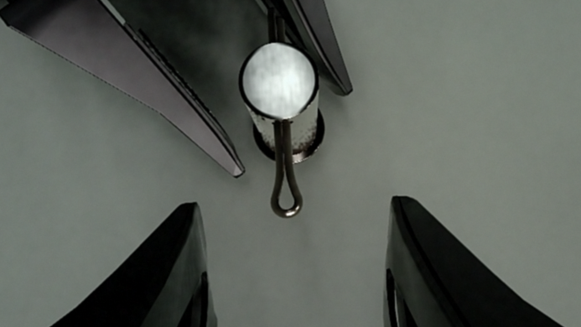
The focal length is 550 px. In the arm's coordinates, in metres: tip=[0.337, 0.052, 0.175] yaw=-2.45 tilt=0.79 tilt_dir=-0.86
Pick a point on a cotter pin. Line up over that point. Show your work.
Cotter pin: at (285, 132)
Where the gripper would land: (301, 233)
Gap right in the image: about -0.001 m
Gap up in the image: about 0.024 m
Image right, in the arm's axes = (cos(yaw), sin(yaw)) = (cos(-2.45), sin(-2.45)) = (-0.770, -0.638)
Image up, in the arm's axes = (-sin(yaw), cos(yaw)) = (0.638, -0.770)
Move = gap right * image right + gap up * image up = -0.001 * (-0.770, -0.638) + 0.024 * (0.638, -0.770) = (0.016, -0.018) m
Target = tip + move = (0.337, 0.052) + (0.016, -0.018) = (0.353, 0.034) m
Distance to move = sqrt(0.016^2 + (-0.018)^2) = 0.024 m
Lined up before the move (within 0.02 m)? 0.024 >= 0.02, so no
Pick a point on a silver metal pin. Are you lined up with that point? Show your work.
Silver metal pin: at (288, 89)
Where the gripper would land: (301, 233)
Gap right in the image: about 0.000 m
Gap up in the image: about 0.034 m
Image right, in the arm's axes = (cos(yaw), sin(yaw)) = (cos(-2.45), sin(-2.45)) = (-0.770, -0.638)
Image up, in the arm's axes = (-sin(yaw), cos(yaw)) = (0.638, -0.770)
Move = gap right * image right + gap up * image up = 0.000 * (-0.770, -0.638) + 0.034 * (0.638, -0.770) = (0.022, -0.026) m
Target = tip + move = (0.337, 0.052) + (0.022, -0.026) = (0.359, 0.026) m
Distance to move = sqrt(0.022^2 + (-0.026)^2) = 0.034 m
Lined up (within 0.02 m)? 0.034 >= 0.02, so no
